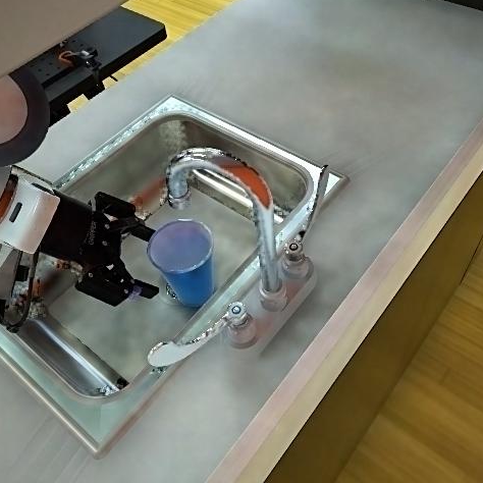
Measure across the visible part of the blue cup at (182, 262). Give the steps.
True span ~ 8.2 cm
Endpoints: (152, 262), (212, 262)
Apparent span = 212 - 152 = 60 px
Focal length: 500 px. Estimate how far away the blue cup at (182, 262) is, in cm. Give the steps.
Distance from the camera = focal length * true span / apparent span = 500 * 8.2 / 60 = 68.3 cm
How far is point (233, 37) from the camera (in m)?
0.962
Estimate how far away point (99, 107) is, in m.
0.857
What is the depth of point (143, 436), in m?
0.514
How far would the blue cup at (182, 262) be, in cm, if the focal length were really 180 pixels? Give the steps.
Distance from the camera = focal length * true span / apparent span = 180 * 8.2 / 60 = 24.6 cm
